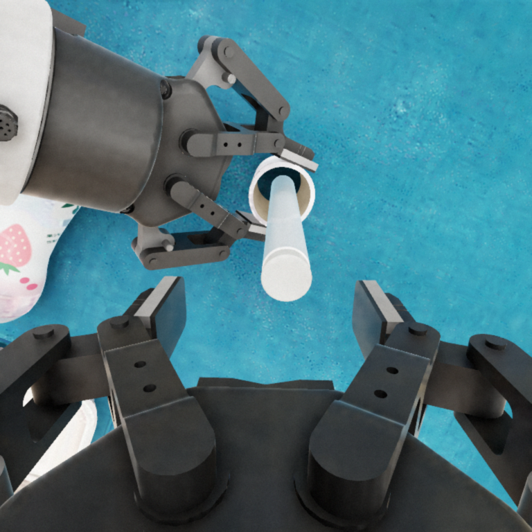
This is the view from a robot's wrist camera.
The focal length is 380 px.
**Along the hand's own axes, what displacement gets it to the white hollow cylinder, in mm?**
8 mm left, then 7 mm up, then 166 mm forward.

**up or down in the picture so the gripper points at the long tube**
Up.

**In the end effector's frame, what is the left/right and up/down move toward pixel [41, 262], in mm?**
203 mm left, then 45 mm down.

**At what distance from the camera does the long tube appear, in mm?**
212 mm.

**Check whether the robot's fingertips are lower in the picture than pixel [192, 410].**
No.

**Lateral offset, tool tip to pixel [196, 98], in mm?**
39 mm left.

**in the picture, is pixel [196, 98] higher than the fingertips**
Yes.

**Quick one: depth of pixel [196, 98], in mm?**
196 mm.

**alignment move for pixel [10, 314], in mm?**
231 mm left, then 89 mm down.

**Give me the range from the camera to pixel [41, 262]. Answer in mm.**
334 mm.

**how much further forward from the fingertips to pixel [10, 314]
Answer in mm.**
157 mm.

